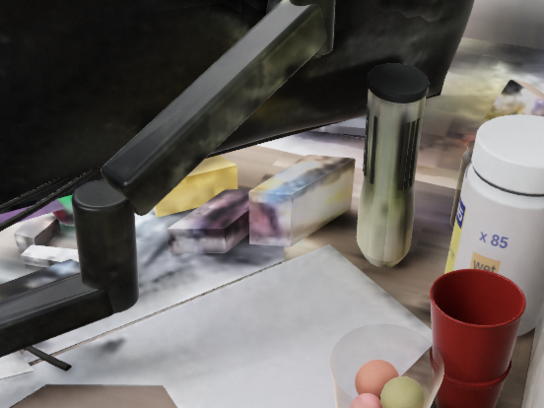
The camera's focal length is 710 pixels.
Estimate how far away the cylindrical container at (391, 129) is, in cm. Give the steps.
True size: about 22.5 cm
Opposite edges: (376, 265), (400, 63)
Apparent size = sqrt((400 - 376)^2 + (265 - 63)^2) = 203 px
Depth = focal length * true size / apparent size = 710 * 22.5 / 203 = 78.7 cm
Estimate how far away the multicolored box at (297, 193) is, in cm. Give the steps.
True size: about 8.9 cm
Opposite edges: (282, 170), (319, 228)
Apparent size = sqrt((319 - 282)^2 + (228 - 170)^2) = 69 px
Depth = focal length * true size / apparent size = 710 * 8.9 / 69 = 91.6 cm
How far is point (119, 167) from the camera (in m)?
0.58
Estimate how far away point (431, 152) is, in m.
1.35
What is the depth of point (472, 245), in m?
0.70
